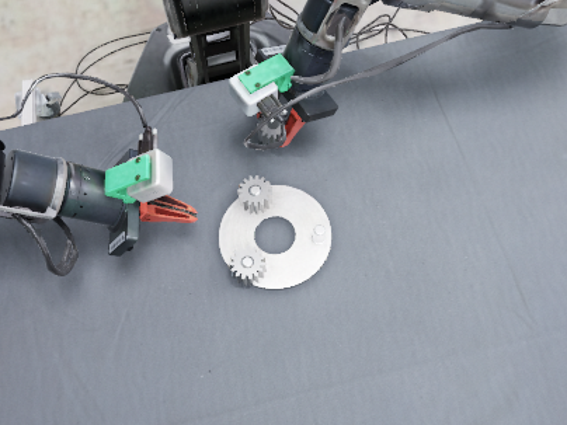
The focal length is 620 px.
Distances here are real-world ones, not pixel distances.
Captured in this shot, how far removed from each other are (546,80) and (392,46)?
0.210m

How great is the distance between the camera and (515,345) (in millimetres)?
701

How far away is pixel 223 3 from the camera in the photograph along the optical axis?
3.634 ft

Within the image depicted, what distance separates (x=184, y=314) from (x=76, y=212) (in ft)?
0.604

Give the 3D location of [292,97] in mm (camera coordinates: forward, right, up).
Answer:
(712, 10, 130)

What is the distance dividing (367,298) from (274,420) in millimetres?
176

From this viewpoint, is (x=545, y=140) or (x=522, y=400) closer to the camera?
(x=522, y=400)

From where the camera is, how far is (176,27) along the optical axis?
1115 mm

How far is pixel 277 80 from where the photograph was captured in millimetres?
703

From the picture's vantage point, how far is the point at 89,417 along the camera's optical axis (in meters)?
0.675

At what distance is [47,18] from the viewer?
2.089 metres

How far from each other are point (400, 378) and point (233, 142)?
365mm

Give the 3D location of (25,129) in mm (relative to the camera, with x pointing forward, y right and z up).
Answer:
(838, -350, 112)

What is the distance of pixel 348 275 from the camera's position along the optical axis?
2.429 feet

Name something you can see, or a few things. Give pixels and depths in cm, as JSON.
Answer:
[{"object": "silver carrier plate", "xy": [289, 265], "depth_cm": 73.9}, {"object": "silver gear", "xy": [235, 268], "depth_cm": 71.1}]

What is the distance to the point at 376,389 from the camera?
0.683 meters

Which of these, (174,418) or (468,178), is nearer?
(174,418)

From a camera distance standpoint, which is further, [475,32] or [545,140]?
[475,32]
